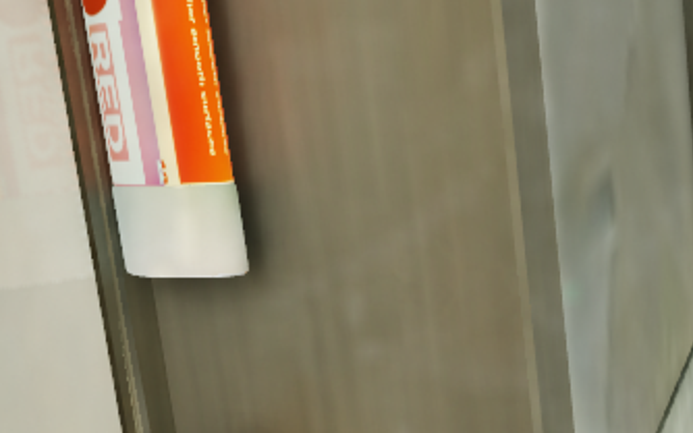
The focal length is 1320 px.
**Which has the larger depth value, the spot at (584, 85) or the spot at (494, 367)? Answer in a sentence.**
The spot at (584, 85), it's more distant.

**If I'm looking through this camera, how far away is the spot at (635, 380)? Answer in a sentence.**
Its depth is about 779 mm.

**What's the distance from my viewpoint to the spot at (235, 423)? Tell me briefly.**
Approximately 252 mm.

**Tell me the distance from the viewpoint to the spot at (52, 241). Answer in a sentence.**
The depth is 225 mm.

